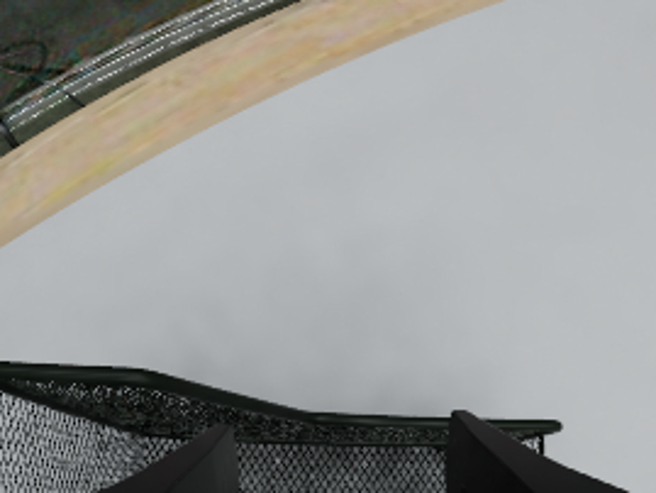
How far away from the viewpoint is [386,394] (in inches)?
10.60

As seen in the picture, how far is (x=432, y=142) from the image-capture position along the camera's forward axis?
0.323 m

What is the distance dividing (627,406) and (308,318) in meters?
0.166

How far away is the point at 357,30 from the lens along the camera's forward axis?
1.289ft

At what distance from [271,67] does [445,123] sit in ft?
0.410

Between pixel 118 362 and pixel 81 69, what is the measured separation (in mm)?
985

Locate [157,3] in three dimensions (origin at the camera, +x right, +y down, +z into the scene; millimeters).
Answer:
(-375, -541, 1210)

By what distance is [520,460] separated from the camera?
67 millimetres

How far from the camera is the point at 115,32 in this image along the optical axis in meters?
1.180

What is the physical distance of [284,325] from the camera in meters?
0.284

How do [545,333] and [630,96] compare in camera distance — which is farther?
[630,96]

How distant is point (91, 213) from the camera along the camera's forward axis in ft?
1.022

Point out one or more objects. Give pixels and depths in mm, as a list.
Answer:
- black wire mesh basket (245, 406): 142 mm

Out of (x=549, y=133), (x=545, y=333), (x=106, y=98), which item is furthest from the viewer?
(x=106, y=98)

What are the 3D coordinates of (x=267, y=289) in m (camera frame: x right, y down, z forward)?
(-0.030, 0.021, 0.291)

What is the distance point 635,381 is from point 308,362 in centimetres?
16.5

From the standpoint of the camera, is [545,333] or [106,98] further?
[106,98]

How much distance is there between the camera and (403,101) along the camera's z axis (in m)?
0.335
